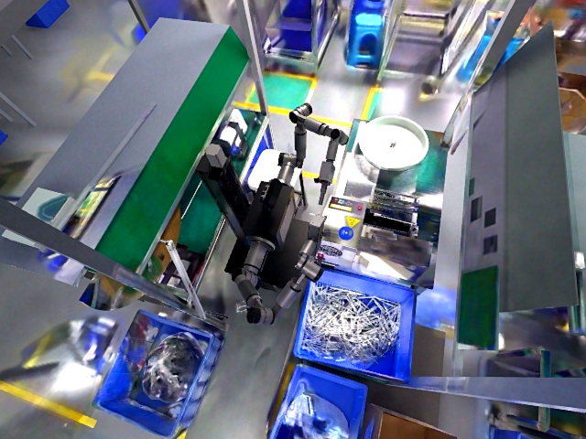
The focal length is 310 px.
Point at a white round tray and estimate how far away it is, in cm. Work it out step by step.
Location: (398, 132)
Edge pixels: (358, 143), (428, 143)
Span in pixels = 428 − 358 = 70 px
Real span ≈ 40.0 cm
Depth = focal length × real span / span in pixels = 310 × 40.0 / 70 = 177.1 cm
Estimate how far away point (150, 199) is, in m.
1.281
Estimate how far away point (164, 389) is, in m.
1.863
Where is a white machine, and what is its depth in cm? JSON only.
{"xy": [363, 235], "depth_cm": 133.0}
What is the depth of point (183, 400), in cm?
206.2
